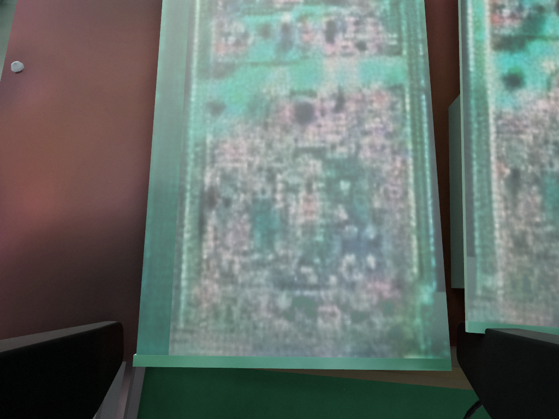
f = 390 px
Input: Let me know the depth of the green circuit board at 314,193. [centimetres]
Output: 9.4
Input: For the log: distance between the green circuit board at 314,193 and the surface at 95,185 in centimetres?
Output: 6.9
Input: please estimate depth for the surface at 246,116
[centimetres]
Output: 9.9
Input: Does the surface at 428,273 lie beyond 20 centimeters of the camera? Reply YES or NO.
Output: NO.
